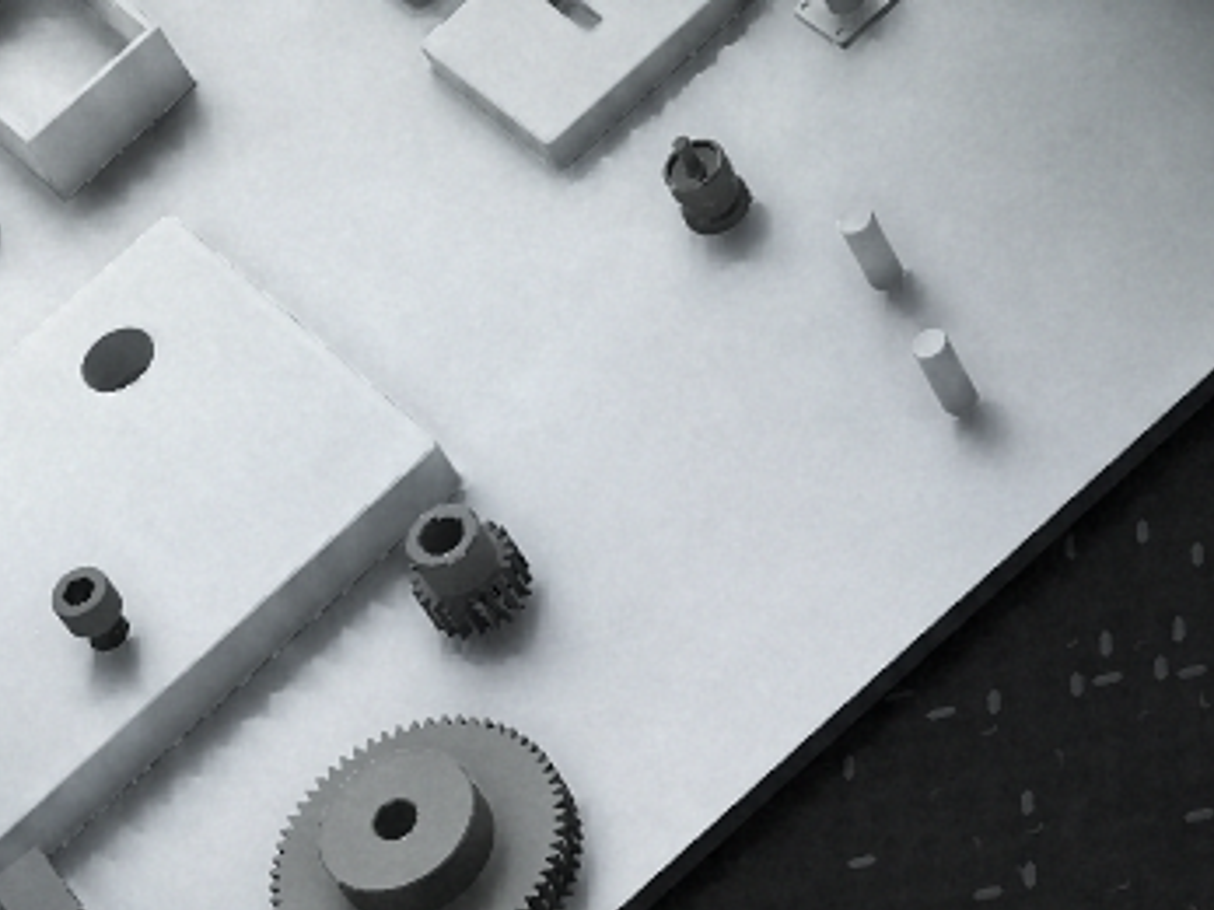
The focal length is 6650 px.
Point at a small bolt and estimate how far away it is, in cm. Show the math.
Location: (78, 603)
Endpoints: (66, 574), (118, 644)
Apparent size = √((118 − 66)² + (644 − 574)²) = 87 px
True size ≈ 1.8 cm
Distance = focal length × true size / apparent size = 6650 × 1.8 / 87 = 137.6 cm
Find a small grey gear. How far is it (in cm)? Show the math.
Location: (456, 554)
Endpoints: (427, 513), (500, 622)
Apparent size = √((500 − 427)² + (622 − 513)²) = 131 px
True size ≈ 2.7 cm
Distance = focal length × true size / apparent size = 6650 × 2.7 / 131 = 137.1 cm
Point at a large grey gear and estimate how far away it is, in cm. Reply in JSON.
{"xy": [421, 901], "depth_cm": 128.8}
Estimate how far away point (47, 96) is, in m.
1.48
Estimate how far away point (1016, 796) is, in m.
1.27
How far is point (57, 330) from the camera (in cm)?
141.8
